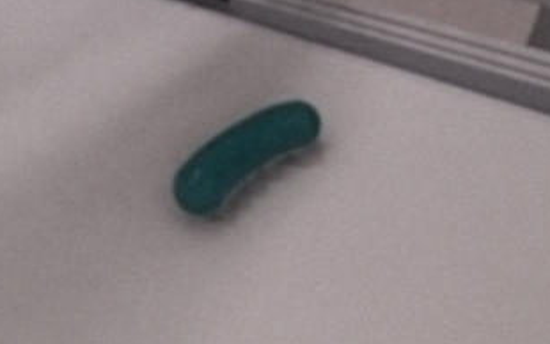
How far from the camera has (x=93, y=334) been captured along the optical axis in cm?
16.4

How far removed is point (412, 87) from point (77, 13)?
22.7 centimetres

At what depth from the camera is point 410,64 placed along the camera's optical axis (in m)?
0.27

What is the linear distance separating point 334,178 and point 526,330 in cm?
8.8

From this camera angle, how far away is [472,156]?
0.22 metres

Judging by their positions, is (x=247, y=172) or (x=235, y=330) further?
(x=247, y=172)

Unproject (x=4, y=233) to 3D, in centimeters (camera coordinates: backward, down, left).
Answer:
(-18.9, 2.0, 10.1)

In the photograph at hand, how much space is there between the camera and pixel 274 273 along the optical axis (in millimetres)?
177

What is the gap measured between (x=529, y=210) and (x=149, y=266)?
15.4 cm

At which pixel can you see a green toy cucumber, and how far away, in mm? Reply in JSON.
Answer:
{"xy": [259, 137], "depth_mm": 193}

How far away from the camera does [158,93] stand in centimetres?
24.8

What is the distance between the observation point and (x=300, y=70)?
0.867 ft

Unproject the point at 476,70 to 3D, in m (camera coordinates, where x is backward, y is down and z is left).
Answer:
(-0.252, -0.059, -0.116)

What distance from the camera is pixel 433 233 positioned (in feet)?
0.62

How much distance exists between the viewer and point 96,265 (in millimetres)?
180

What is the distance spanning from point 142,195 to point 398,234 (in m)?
0.10

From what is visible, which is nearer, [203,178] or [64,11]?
[203,178]

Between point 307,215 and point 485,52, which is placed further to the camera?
point 485,52
